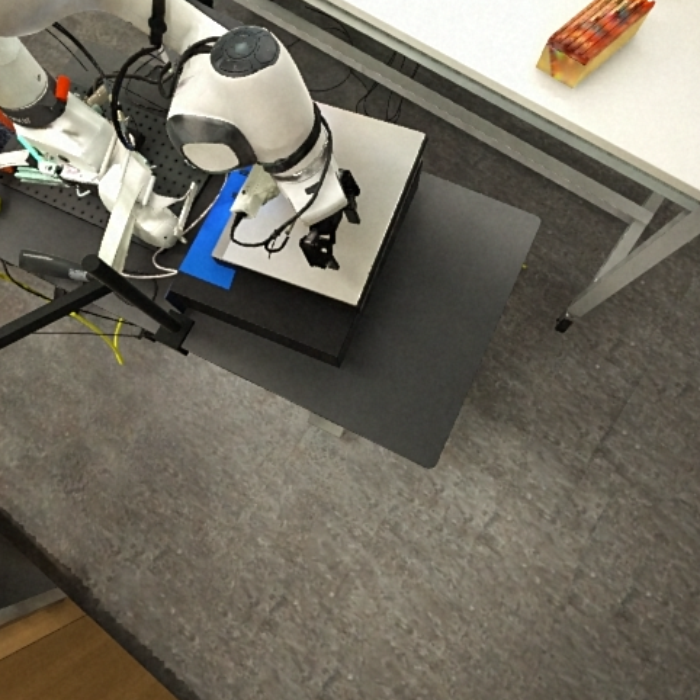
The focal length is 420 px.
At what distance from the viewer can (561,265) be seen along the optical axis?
5.721ft

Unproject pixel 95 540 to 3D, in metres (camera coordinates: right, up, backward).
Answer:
(-0.919, -0.689, -1.479)

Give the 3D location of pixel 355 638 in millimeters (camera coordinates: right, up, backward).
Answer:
(16, -969, -1380)

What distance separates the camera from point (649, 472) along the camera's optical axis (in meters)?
1.514

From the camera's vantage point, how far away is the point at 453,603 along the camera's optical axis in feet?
4.610

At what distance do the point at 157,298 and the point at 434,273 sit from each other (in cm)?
59.6

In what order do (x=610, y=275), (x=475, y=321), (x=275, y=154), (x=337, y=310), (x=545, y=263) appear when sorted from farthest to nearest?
1. (x=545, y=263)
2. (x=610, y=275)
3. (x=475, y=321)
4. (x=337, y=310)
5. (x=275, y=154)

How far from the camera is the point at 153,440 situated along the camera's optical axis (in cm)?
157.5

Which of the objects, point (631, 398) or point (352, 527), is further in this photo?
point (631, 398)

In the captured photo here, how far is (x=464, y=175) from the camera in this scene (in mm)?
1869

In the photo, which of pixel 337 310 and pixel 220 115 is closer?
pixel 220 115

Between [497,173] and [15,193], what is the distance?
1702 millimetres

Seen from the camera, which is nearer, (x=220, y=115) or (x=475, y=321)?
(x=220, y=115)

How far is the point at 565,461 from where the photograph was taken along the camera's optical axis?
5.018 feet

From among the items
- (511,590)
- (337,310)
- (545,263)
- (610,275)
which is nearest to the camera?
(337,310)

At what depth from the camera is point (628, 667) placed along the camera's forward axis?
1.345m

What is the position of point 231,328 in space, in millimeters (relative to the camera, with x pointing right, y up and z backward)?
(-249, 43, -889)

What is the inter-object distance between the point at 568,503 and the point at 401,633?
2.406 feet

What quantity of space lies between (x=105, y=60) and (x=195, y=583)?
1.579 metres

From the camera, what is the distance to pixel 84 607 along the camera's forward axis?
141.8cm

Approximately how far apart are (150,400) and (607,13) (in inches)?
68.86

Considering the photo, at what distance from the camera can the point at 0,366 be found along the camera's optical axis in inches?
65.67

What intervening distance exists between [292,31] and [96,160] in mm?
1388
